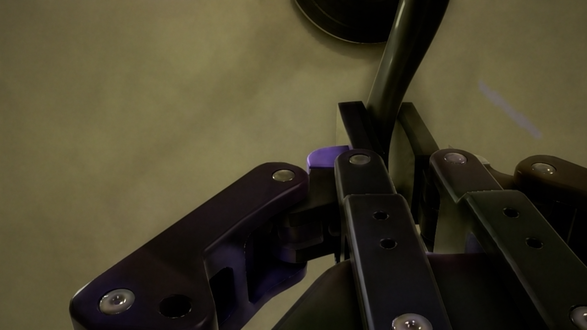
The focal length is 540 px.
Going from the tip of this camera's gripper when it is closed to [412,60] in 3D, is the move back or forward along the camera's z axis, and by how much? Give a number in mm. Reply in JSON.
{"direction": "back", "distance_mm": 20}

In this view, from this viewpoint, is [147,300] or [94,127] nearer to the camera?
[147,300]

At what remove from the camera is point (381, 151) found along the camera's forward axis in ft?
0.447

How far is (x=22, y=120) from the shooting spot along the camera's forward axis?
20.2cm

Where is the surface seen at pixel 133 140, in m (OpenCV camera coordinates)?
(-0.061, -0.010, 0.207)

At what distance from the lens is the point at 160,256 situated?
3.77 inches

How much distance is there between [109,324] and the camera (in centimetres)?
8.2

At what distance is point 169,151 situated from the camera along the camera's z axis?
0.209 metres

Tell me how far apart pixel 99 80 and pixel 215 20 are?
0.160 feet

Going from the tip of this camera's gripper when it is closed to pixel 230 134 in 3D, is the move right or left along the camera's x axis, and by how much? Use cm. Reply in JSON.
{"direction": "left", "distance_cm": 5.0}

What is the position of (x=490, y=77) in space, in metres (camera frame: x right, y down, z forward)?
(0.078, -0.034, 0.213)

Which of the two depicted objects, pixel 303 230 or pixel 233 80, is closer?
pixel 303 230

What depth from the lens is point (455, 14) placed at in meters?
0.206

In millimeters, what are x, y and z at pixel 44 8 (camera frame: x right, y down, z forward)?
(-89, -56, 194)

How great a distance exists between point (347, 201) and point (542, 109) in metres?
0.148

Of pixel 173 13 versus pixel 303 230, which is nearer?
pixel 303 230

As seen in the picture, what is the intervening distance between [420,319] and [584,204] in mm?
59

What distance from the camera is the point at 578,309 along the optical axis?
7.7 centimetres

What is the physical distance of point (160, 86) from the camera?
203 mm

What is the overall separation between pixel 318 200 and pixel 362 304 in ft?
0.143

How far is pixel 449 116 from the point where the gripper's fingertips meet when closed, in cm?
5.7

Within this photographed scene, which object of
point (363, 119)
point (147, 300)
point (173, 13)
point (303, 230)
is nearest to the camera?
point (147, 300)

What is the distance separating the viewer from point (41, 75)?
0.199 metres

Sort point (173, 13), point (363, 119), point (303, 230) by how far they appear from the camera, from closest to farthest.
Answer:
point (303, 230) → point (363, 119) → point (173, 13)

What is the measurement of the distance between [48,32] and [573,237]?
180 millimetres

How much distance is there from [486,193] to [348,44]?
0.372ft

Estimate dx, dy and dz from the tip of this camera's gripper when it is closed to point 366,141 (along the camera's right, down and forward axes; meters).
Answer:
(-0.007, 0.004, -0.031)
